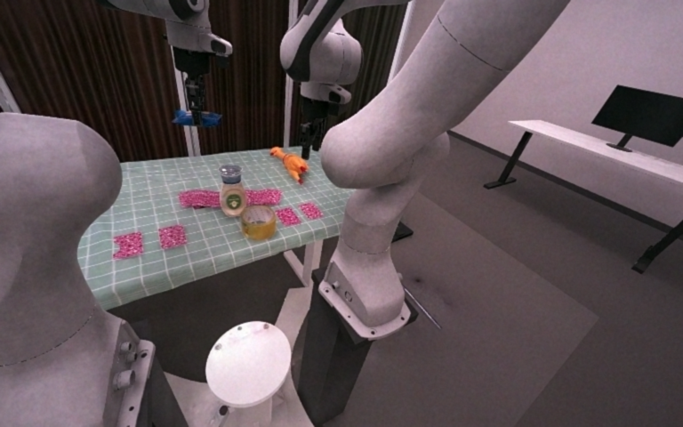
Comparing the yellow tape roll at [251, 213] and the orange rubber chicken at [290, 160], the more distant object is the orange rubber chicken.
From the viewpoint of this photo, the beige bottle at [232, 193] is 29.9 inches away.
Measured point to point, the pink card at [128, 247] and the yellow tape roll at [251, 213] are 11.7 inches apart.
